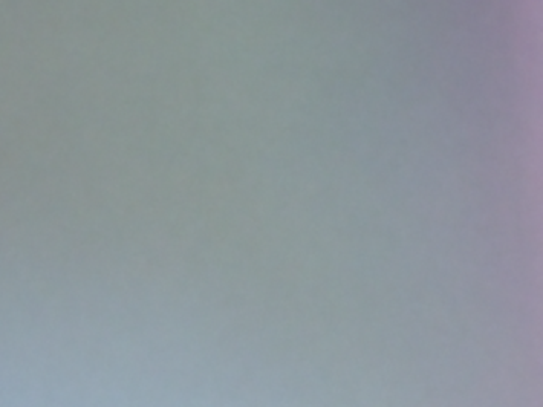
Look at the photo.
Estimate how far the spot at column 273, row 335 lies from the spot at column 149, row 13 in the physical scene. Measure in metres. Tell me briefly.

About 0.031m apart.

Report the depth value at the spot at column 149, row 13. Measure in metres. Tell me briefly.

Around 0.130m.

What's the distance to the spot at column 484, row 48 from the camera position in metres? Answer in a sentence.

It's roughly 0.128m from the lens.

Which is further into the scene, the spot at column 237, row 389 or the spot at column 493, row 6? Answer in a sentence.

The spot at column 493, row 6 is deeper.

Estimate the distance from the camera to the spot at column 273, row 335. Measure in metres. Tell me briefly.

Depth: 0.112m.

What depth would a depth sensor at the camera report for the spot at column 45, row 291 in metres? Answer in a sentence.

I'd say 0.115m.

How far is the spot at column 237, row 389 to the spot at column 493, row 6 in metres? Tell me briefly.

About 0.038m.

